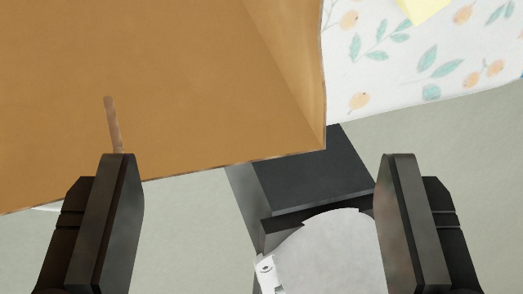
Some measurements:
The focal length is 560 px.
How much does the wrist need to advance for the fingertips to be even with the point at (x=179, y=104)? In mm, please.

About 63 mm along the axis.

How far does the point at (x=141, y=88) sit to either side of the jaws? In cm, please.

Approximately 4.5 cm left.

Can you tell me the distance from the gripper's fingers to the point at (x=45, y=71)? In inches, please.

Looks like 5.1 in.

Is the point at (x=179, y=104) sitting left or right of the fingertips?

Left, that's it.

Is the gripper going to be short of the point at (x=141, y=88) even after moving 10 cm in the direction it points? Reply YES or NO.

NO

